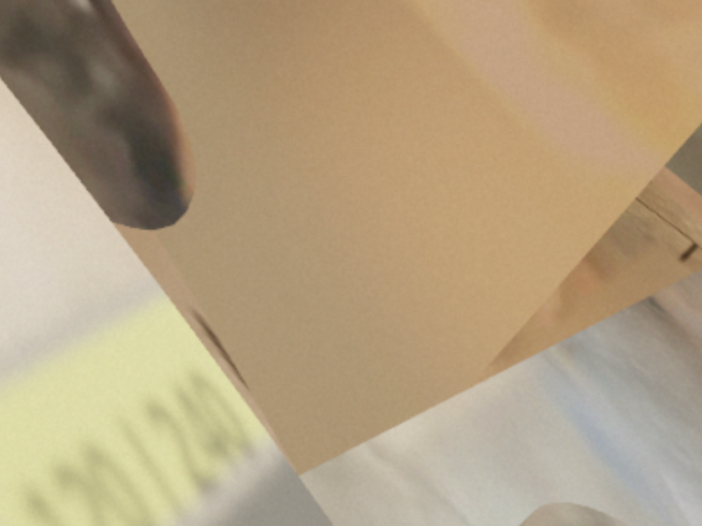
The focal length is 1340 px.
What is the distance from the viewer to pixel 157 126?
3.169ft

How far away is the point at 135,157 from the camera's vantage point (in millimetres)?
904

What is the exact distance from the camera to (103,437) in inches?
5.32

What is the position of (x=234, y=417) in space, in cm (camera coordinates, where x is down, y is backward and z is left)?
(1.8, -15.6, 1.4)

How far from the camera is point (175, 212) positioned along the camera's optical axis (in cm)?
88.3

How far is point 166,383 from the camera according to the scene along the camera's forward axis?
0.15 metres

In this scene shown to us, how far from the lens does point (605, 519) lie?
0.23m

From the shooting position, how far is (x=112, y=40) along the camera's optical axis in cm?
106.3

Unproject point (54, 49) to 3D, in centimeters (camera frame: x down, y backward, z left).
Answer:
(-15.9, -97.4, 22.0)

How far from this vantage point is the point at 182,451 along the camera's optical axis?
5.68 inches

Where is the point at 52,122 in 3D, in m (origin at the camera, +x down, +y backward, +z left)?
(-0.093, -0.870, 0.197)

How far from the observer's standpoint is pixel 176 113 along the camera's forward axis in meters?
1.01
